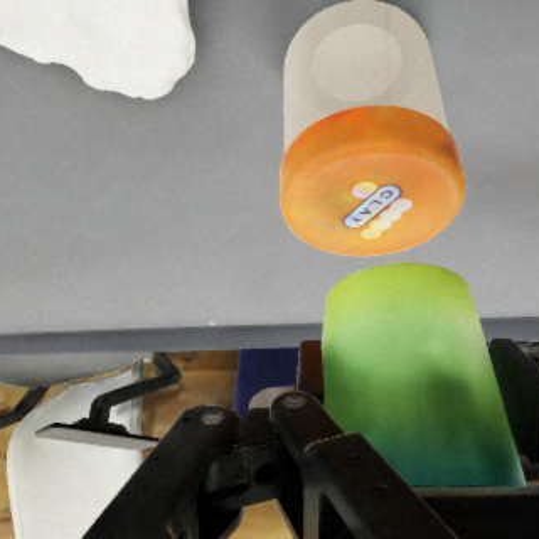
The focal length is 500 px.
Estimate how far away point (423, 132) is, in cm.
17.2
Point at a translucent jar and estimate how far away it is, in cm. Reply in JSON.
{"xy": [393, 68], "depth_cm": 18.8}
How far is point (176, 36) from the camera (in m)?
0.207
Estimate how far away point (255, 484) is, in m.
0.114
